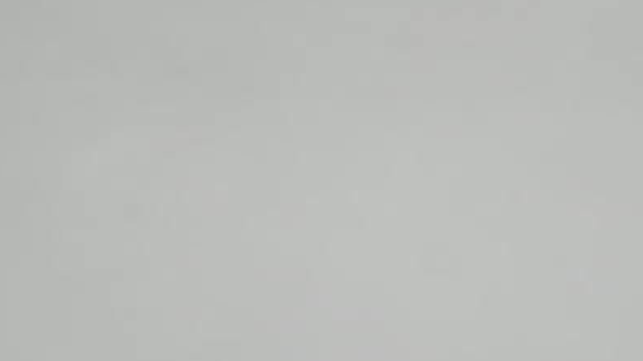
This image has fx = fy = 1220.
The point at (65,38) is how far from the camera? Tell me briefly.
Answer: The point at (65,38) sits about 46.3cm away.
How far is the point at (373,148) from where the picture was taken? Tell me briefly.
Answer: Around 42.4cm.
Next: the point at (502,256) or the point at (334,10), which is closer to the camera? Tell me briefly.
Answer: It's the point at (502,256).
